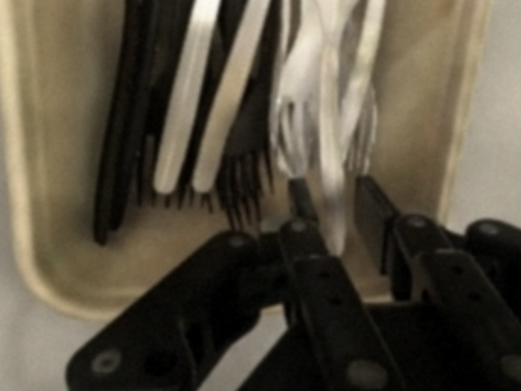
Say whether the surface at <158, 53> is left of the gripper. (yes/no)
Yes
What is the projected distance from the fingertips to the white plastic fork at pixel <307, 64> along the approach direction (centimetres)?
Roughly 1.7 centimetres
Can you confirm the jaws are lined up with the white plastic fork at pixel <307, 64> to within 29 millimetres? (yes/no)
No
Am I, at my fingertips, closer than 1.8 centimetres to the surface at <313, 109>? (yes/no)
No
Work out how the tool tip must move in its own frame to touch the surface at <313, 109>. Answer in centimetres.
Left by 0.5 centimetres, up by 3.2 centimetres and forward by 2.2 centimetres
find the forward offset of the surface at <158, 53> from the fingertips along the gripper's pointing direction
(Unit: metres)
Roughly 0.022 metres
